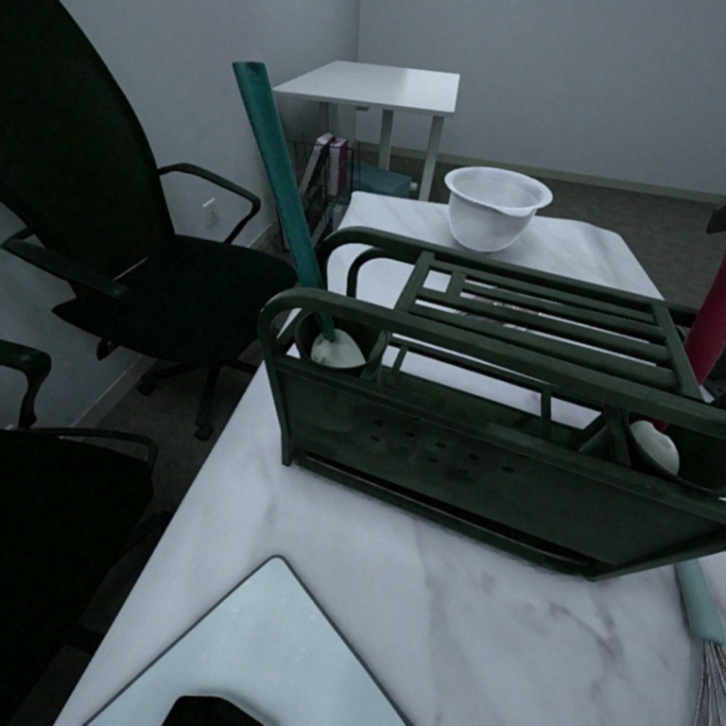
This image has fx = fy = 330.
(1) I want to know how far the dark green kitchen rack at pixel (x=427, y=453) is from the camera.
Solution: Looks like 27.8cm.
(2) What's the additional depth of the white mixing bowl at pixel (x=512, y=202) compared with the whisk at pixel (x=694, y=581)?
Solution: It's 43.9cm deeper.
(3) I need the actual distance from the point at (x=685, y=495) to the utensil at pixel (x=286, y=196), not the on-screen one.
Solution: Around 32.4cm.
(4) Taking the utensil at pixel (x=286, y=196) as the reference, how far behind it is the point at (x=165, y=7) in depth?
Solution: by 82.8cm
